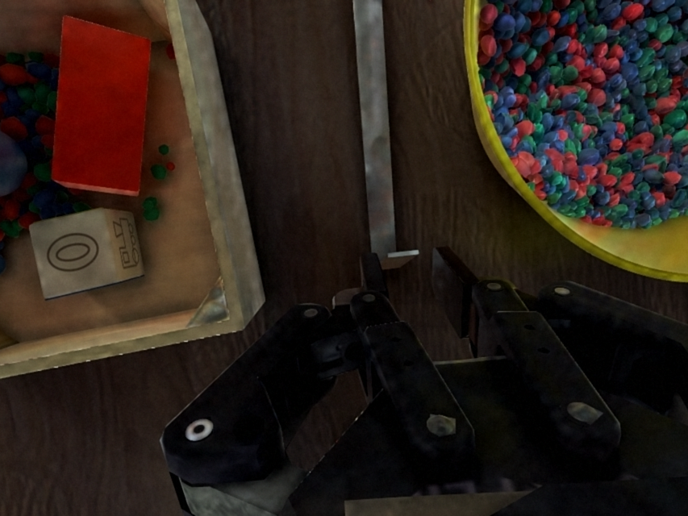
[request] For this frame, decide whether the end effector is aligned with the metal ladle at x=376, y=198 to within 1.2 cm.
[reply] No
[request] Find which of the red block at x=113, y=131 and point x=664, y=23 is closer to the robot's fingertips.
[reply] The red block at x=113, y=131
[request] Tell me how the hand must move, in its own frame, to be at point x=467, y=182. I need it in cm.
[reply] Right by 3.9 cm, then up by 2.8 cm, then forward by 4.5 cm
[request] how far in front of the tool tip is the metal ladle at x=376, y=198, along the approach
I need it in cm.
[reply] Roughly 3.3 cm
